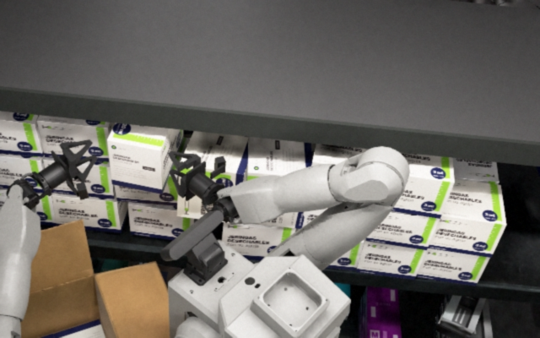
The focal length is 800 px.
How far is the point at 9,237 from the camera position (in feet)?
6.463

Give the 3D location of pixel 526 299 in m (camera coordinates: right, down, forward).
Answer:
(0.820, 0.416, 2.554)

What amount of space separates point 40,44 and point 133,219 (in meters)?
0.608

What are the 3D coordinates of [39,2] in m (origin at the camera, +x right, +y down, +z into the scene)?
(-0.668, -0.482, 2.318)

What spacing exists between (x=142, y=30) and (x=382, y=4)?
733mm

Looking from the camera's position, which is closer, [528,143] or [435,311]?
[528,143]

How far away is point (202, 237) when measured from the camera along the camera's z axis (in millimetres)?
1870

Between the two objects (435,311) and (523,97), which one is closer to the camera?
(523,97)

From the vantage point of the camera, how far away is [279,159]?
2.250 m

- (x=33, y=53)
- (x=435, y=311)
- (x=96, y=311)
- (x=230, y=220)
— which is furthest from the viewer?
(x=435, y=311)

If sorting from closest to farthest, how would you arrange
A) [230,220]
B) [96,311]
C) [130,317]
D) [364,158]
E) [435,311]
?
[364,158], [230,220], [130,317], [96,311], [435,311]

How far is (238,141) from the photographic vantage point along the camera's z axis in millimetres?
2302

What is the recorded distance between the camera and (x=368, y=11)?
2.406 m

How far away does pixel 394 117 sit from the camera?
6.858ft

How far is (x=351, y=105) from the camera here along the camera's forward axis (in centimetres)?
211.2

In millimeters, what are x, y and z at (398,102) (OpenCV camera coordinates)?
(343, -176, 2133)

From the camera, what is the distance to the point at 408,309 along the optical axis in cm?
315.9

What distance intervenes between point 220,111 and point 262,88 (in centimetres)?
14.6

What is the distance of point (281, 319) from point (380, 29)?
1.021 metres

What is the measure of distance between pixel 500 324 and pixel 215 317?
168.4cm

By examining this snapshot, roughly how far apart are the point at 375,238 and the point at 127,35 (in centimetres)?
92.5

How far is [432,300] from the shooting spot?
319.8cm

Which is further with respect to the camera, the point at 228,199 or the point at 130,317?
the point at 130,317
